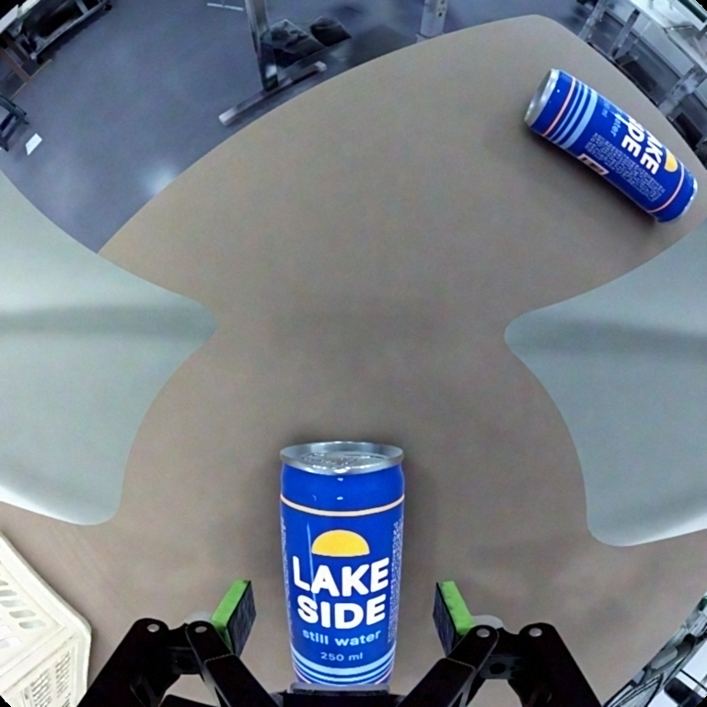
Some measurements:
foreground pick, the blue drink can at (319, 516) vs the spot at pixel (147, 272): The blue drink can at (319, 516)
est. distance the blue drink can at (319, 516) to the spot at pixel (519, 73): 0.344 meters
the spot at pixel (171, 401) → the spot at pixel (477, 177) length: 0.224 meters
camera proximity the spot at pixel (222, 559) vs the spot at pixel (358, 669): The spot at pixel (358, 669)
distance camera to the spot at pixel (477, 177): 0.182 meters
